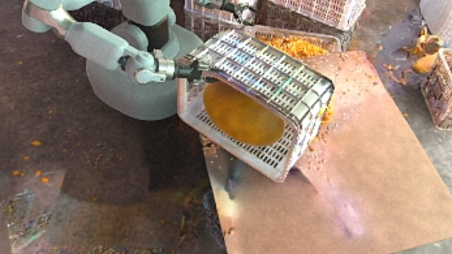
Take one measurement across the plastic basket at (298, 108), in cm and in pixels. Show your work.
Physical size: about 58.4 cm
Edge pixels: (185, 54), (313, 137)
Apparent size = sqrt((313 - 185)^2 + (137 - 54)^2) = 153 px
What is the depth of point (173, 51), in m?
2.098
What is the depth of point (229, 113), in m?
1.575
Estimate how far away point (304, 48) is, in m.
2.225
